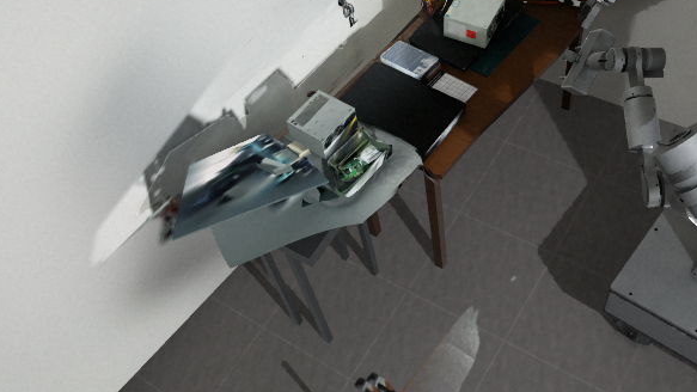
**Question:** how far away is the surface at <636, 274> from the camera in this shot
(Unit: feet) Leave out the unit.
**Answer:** 7.3

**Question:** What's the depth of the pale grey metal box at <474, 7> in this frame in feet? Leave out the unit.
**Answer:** 7.7

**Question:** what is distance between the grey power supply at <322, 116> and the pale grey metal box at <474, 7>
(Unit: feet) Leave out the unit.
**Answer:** 2.2

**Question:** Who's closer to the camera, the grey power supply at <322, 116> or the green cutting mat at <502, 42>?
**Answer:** grey power supply

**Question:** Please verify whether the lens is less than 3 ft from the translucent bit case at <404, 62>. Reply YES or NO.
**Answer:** NO

